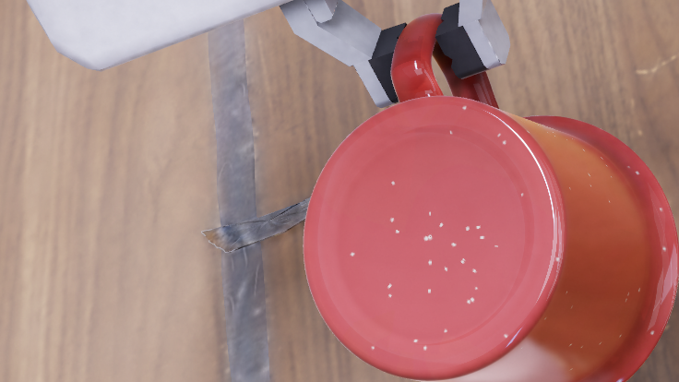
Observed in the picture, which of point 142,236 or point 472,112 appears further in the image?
point 142,236

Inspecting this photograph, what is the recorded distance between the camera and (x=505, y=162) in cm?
94.3

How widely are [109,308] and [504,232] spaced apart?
35.5cm

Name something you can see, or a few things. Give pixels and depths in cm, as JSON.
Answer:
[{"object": "red cup", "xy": [495, 201], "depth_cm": 94.4}]

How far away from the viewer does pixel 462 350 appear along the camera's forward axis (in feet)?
3.087

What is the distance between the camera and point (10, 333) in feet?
4.233

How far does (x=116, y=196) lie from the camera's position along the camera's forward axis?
1.311 m

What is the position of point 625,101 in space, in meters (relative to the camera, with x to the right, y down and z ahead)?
(0.102, -0.032, 1.192)

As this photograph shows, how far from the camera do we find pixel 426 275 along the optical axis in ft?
3.118

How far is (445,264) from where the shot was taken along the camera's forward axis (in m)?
0.948

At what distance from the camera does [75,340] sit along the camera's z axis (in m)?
1.267

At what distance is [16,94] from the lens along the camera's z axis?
139.0 centimetres

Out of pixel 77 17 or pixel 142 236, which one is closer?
pixel 77 17

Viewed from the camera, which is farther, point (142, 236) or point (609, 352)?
point (142, 236)

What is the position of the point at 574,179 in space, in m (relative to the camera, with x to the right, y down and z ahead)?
(0.067, -0.003, 0.952)

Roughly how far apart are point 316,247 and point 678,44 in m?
0.273

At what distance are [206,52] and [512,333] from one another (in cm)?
42.9

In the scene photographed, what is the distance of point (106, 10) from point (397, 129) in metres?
0.098
